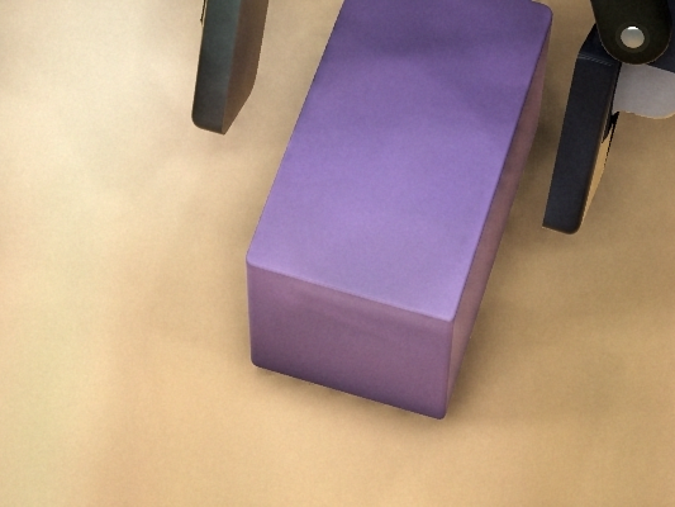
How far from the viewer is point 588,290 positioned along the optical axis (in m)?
0.483

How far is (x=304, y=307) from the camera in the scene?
448mm

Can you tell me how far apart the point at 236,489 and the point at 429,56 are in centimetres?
8.7

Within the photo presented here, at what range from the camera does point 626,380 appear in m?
0.473

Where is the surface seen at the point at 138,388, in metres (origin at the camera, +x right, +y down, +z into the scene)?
(-0.037, 0.025, 0.471)

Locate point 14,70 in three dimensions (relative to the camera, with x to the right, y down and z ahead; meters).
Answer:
(-0.065, -0.037, 0.508)

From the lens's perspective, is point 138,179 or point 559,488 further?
point 138,179

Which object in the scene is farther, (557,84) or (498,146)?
(557,84)

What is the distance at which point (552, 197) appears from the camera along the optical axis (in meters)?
0.445

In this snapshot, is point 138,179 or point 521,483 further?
point 138,179

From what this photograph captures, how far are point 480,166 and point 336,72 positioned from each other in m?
0.033

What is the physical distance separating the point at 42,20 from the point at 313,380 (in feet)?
0.328

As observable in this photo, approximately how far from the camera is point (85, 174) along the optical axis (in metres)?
0.495

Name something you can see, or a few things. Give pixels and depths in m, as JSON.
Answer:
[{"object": "purple block", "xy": [347, 235], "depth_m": 0.444}]

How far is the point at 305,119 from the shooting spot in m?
0.457

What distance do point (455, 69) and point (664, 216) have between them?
0.057 m

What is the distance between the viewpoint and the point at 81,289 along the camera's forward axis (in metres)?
0.482

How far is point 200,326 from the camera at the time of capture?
478mm
